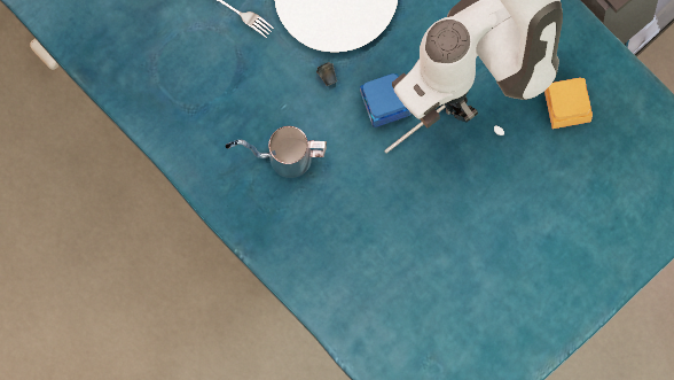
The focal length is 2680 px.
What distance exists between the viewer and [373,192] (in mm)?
4404

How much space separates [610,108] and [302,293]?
1.953 ft

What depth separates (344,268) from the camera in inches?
172.20

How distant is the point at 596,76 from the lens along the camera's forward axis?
443.8 centimetres

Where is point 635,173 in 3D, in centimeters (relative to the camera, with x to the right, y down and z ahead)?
(49.1, -2.6, 439.5)

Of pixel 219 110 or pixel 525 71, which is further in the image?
pixel 219 110

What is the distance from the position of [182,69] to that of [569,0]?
0.656 meters

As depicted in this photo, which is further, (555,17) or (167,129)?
(167,129)

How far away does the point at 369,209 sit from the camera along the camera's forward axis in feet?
14.425

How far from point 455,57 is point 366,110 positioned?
1.247 ft

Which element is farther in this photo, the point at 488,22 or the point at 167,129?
the point at 167,129

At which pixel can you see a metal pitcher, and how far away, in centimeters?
[295, 161], 442.0 centimeters

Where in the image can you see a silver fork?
(251,16)

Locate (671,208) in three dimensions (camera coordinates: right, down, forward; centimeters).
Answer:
(54.7, 3.0, 437.8)

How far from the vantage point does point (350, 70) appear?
4.457 meters

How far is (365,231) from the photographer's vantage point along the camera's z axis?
4388mm

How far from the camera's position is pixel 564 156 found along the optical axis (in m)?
4.406

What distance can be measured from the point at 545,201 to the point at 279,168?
0.440 metres

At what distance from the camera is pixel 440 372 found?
14.191ft
